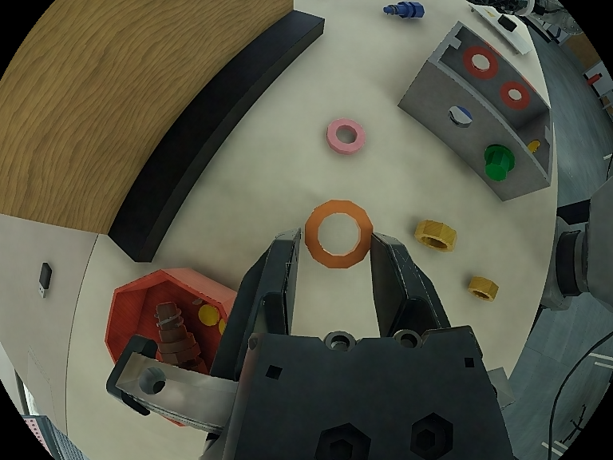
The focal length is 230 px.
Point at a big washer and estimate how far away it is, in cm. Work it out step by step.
Position in the image: (338, 207)
Opposite edges: (339, 199), (339, 268)
Apparent span = 268 - 199 = 69 px
Real span ≈ 3.1 cm
Distance from the camera = focal length · real span / apparent span = 230 · 3.1 / 69 = 10.3 cm
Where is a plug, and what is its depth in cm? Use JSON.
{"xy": [497, 153], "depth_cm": 12.2}
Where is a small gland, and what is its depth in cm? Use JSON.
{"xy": [409, 6], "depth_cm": 16.5}
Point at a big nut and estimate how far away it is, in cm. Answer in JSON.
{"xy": [430, 235], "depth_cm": 12.8}
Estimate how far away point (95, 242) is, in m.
0.140
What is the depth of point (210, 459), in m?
0.020
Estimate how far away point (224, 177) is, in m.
0.151
